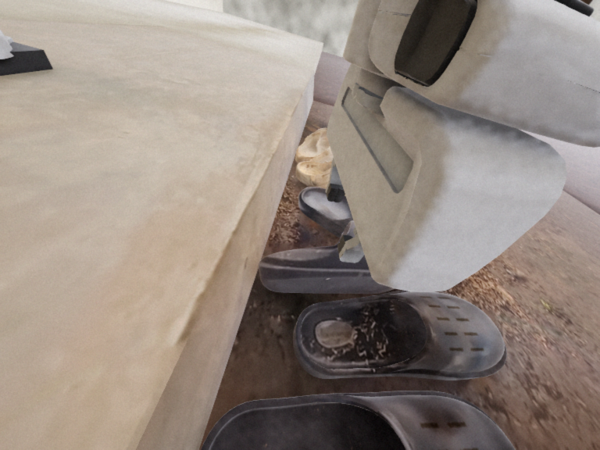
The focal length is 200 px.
The distance between the lens and the dark clog at (325, 337) is 24.8 centimetres.
The estimated depth of the spot at pixel (346, 270) from the camera is 23.8 centimetres.
Along the camera's viewing axis, the spot at pixel (278, 437) is 18.0 centimetres out.
As the crow flies, the dark clog at (325, 337) to the spot at pixel (428, 328) is 12.1 centimetres.
